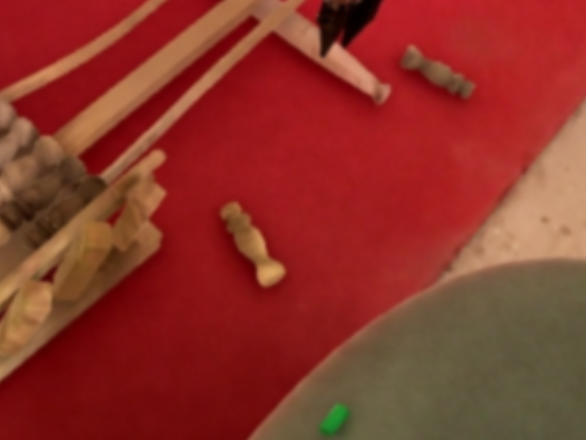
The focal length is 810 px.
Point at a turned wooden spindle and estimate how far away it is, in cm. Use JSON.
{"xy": [438, 77], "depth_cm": 78.0}
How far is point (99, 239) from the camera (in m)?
0.51
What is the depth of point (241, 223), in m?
0.66
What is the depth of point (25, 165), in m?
0.59
